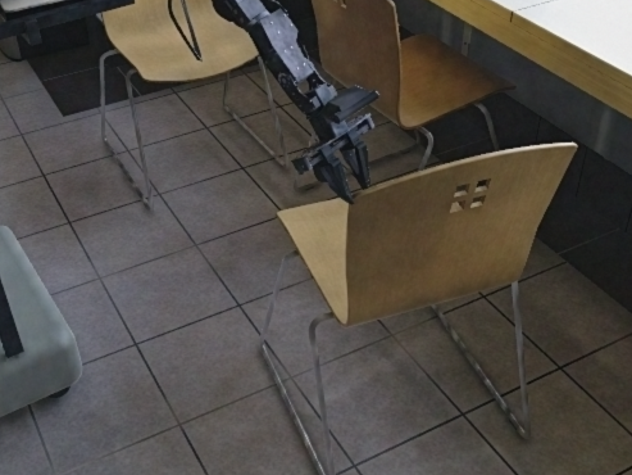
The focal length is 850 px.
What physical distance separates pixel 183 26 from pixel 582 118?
4.188 feet

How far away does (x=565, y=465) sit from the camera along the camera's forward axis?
6.321 ft

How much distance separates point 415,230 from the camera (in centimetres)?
146.3

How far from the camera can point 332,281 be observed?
5.739ft

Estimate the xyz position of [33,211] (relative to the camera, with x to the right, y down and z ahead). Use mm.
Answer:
(-895, -83, 2669)

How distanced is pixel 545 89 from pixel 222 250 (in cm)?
112.5

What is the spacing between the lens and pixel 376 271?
5.021 feet

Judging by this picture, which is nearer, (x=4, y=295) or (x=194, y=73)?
(x=4, y=295)

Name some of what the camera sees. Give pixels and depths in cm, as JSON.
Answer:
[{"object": "wooden chair", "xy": [391, 265], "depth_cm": 152.5}]

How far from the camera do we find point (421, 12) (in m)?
3.131

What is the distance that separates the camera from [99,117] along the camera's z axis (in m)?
3.118

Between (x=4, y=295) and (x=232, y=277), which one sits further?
(x=232, y=277)

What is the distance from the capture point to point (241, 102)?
10.492ft

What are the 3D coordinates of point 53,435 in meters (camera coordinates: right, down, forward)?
(-0.617, 0.465, 1.984)

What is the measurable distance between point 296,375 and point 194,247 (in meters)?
0.595

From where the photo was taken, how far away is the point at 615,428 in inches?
79.04

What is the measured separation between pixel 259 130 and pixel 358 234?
166.7 cm

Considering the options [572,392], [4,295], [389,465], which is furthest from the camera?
[572,392]
